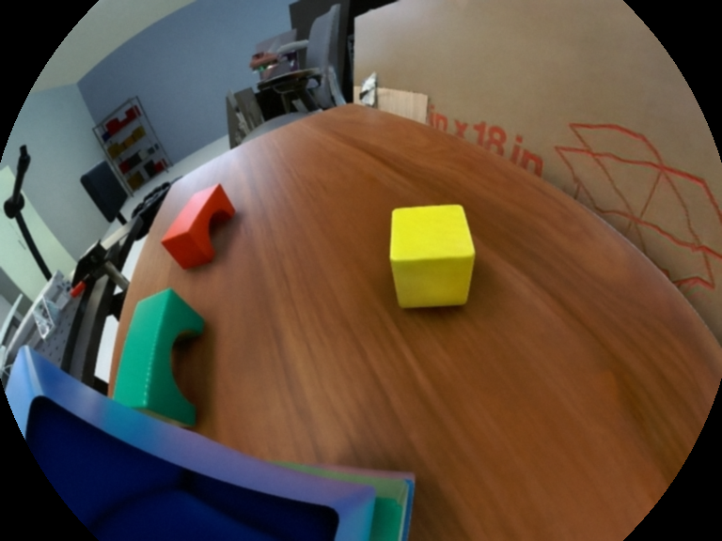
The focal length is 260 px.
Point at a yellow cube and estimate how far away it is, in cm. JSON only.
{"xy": [426, 269], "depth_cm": 8.5}
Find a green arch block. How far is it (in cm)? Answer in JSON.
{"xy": [149, 386], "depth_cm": 6.8}
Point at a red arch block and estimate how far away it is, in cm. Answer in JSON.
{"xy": [192, 221], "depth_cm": 14.2}
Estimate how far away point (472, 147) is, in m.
0.190
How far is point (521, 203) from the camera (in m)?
0.134
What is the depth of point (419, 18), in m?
0.194
